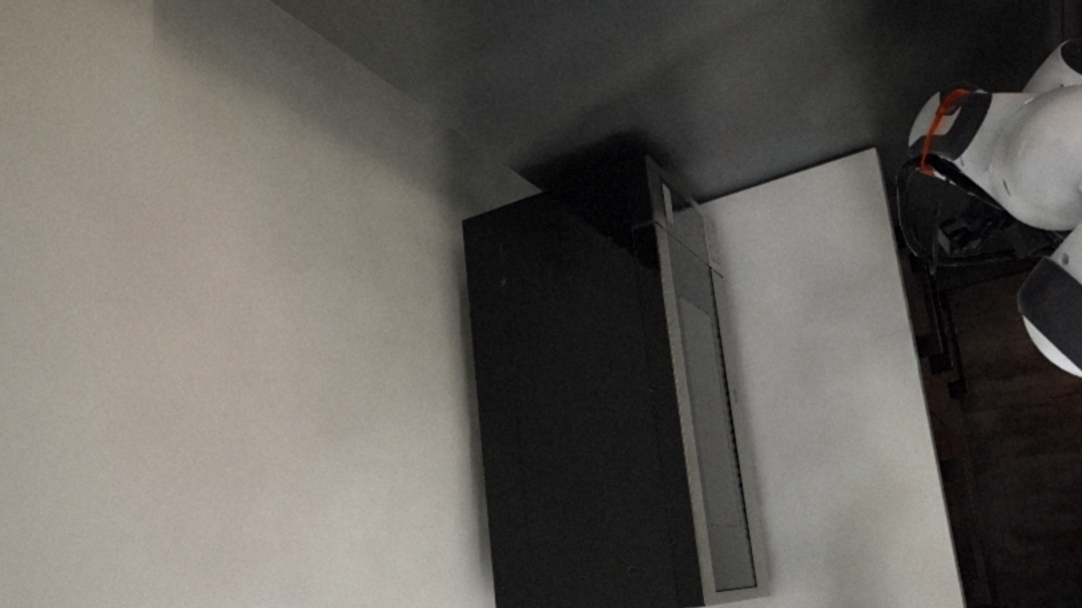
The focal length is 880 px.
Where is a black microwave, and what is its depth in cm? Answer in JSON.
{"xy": [575, 342], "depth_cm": 120.0}
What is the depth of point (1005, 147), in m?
0.663
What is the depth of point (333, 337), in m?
1.105
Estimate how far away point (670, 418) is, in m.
1.120
